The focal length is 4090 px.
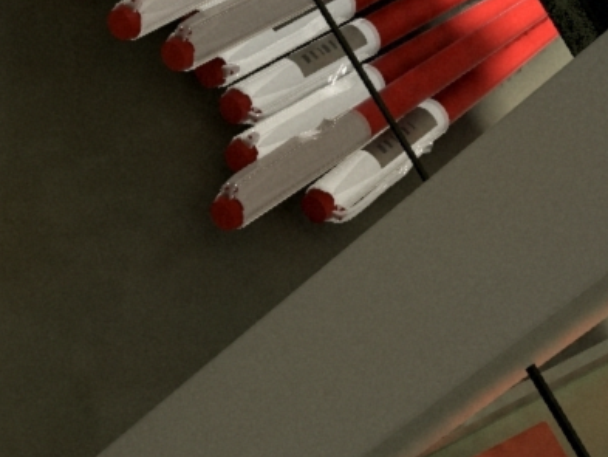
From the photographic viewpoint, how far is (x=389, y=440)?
0.65 metres

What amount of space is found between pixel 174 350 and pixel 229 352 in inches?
15.29

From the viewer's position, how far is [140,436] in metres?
0.70

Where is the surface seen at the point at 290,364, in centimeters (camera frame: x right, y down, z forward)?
(-0.2, 2.2, 65.9)

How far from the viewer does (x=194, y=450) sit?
68.6cm

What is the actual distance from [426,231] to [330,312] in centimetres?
3.0

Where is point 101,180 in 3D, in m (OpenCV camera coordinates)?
(-0.053, -0.013, 1.068)

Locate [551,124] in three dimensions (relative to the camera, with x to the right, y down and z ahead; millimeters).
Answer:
(36, -15, 595)

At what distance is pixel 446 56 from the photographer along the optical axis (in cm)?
112.2

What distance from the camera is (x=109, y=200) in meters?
1.07

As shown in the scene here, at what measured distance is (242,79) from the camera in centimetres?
110.6

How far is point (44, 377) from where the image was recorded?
1.03 m

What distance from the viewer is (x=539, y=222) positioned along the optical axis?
23.79 inches

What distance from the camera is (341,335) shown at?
2.122ft

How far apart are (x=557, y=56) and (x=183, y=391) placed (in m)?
0.50
